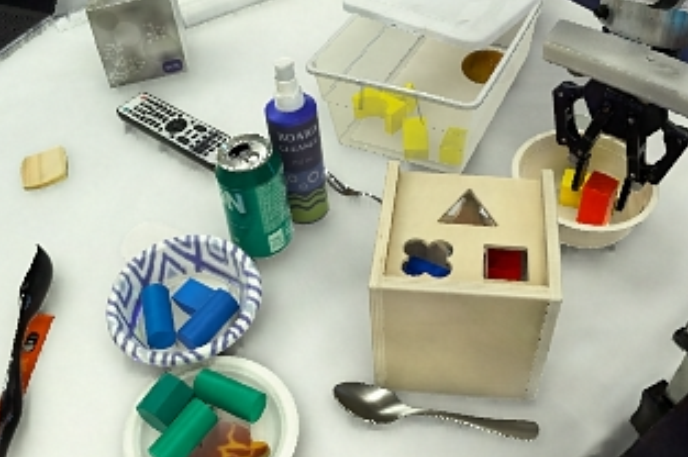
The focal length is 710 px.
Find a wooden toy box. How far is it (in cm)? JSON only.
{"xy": [458, 313], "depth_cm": 51.2}
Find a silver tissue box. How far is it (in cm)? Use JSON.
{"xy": [124, 31], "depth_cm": 90.6}
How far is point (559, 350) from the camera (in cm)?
62.0
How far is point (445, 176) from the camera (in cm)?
59.1
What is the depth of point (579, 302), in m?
0.653
